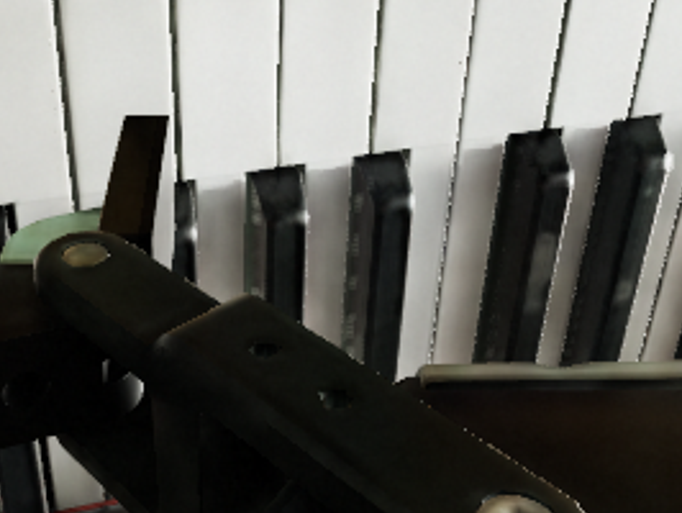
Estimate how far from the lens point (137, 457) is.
Looks like 11.4 cm.
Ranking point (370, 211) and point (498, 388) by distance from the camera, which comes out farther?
Point (370, 211), it's more distant.
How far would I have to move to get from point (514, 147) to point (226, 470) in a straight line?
approx 17.2 cm
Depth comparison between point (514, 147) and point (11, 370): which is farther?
Looks like point (514, 147).
